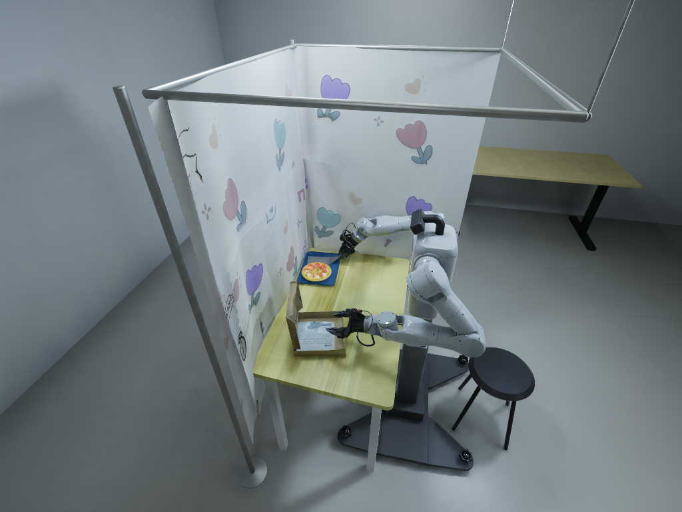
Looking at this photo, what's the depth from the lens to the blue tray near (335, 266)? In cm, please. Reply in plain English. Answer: The blue tray near (335, 266) has a depth from the camera of 205 cm.
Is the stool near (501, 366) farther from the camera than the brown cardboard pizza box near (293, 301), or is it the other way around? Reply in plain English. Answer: Checking the stool near (501, 366) against the brown cardboard pizza box near (293, 301), the farther from the camera turns out to be the stool.
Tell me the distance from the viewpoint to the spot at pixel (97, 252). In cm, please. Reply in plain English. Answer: The estimated depth of the spot at pixel (97, 252) from the camera is 261 cm.
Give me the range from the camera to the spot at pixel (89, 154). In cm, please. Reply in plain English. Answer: In camera coordinates, the spot at pixel (89, 154) has a depth of 244 cm.
